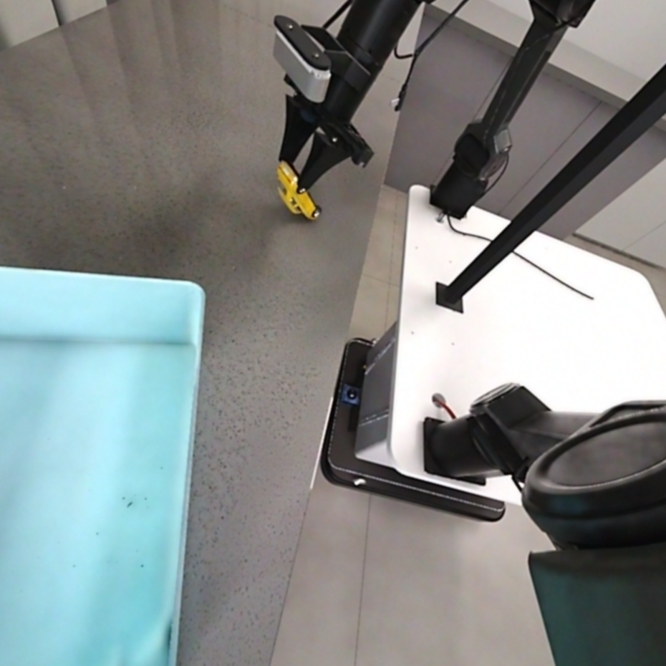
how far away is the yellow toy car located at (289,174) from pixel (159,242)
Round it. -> Approx. 0.19 m
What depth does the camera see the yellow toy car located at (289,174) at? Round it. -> Approx. 0.41 m
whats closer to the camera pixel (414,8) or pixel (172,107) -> Pixel (414,8)
